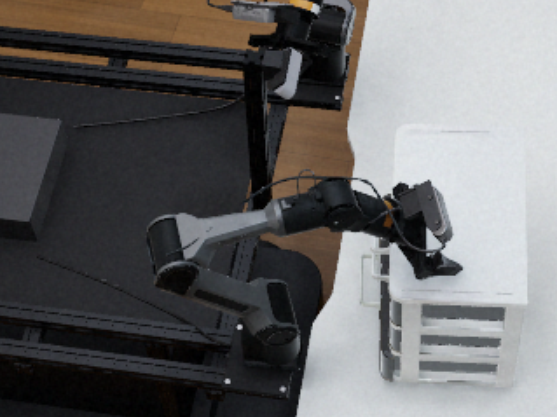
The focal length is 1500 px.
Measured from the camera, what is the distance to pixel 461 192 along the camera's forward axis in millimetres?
2411

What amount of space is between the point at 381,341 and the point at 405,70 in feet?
2.152

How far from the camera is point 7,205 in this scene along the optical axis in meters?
2.689

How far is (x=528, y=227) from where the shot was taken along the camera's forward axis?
2707 millimetres

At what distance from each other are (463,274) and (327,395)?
14.48 inches

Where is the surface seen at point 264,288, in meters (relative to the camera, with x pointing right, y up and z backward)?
(-0.022, -0.128, -2.396)

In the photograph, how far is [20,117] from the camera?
2796 millimetres

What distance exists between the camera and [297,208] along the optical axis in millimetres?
2170

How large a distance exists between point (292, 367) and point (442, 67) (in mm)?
747

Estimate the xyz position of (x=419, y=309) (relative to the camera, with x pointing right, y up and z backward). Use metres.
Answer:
(0.220, -0.157, -2.336)

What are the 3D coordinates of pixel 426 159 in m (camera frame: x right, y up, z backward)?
(0.242, 0.080, -2.452)

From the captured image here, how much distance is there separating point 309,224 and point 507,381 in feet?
1.791

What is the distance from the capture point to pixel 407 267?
233.9 cm

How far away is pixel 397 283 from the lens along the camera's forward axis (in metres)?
2.325

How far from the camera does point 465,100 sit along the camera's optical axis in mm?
2874

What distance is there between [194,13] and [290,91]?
172.7 cm

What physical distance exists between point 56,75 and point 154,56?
0.641ft

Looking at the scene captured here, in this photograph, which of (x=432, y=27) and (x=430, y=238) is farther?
(x=432, y=27)

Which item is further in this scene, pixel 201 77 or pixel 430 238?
pixel 201 77

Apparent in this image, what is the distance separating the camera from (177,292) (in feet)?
7.258
